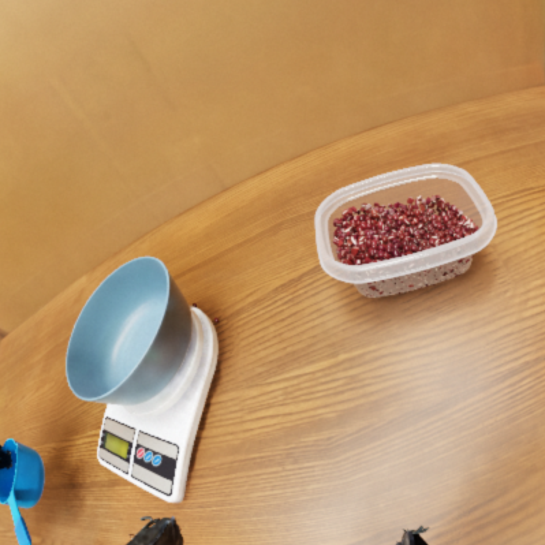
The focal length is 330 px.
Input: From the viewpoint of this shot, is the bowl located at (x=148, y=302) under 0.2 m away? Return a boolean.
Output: false
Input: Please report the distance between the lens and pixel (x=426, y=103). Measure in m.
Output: It's about 0.480 m away.
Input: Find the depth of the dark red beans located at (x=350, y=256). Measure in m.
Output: Looks like 0.284 m.
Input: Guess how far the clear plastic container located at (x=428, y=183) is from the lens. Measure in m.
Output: 0.301 m from the camera.
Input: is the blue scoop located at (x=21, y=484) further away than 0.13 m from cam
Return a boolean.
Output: true
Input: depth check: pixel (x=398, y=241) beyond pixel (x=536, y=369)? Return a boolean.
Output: true
